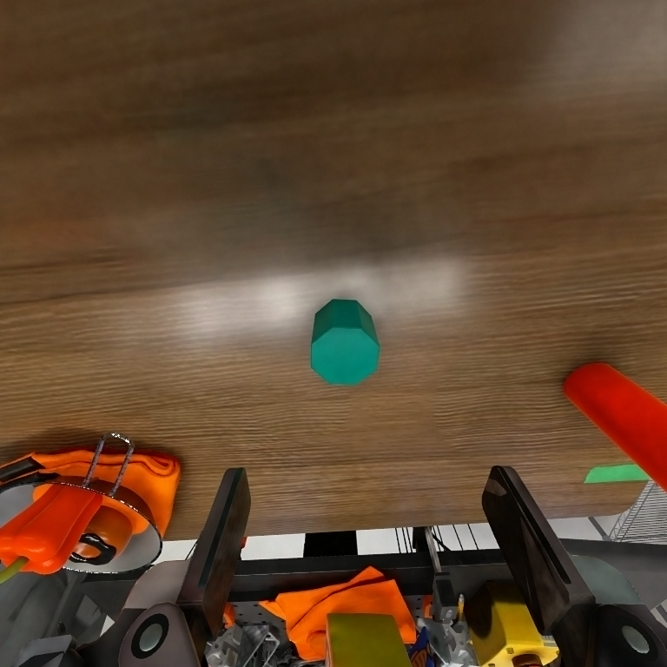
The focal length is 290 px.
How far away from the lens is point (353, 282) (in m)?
0.18

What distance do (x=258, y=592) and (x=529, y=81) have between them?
532mm

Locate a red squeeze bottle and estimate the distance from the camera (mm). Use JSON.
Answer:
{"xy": [647, 442], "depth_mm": 157}

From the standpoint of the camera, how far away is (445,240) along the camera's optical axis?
0.554 ft

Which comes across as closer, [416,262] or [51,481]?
[416,262]

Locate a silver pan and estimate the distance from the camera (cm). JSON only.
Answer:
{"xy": [133, 558], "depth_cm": 27.8}

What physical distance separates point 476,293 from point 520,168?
7.0 cm

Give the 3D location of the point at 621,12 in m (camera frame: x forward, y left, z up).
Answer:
(0.124, -0.124, 0.138)

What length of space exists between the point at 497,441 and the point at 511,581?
253 mm

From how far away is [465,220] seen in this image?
16.4 centimetres

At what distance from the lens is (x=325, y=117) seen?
14.2cm

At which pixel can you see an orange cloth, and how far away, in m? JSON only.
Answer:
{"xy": [304, 607], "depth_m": 0.345}

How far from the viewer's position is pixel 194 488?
10.92 inches

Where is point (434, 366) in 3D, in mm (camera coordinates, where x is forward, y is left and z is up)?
(211, -74, -24)

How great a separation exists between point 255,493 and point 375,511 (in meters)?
0.12

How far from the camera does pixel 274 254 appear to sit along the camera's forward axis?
17.3 cm

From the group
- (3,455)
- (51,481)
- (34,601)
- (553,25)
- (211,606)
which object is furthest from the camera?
(34,601)

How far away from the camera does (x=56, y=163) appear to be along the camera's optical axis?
5.93 inches

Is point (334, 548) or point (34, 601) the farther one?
point (34, 601)

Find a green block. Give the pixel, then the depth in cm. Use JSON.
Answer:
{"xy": [356, 350], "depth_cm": 15.7}

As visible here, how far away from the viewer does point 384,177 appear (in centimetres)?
15.4
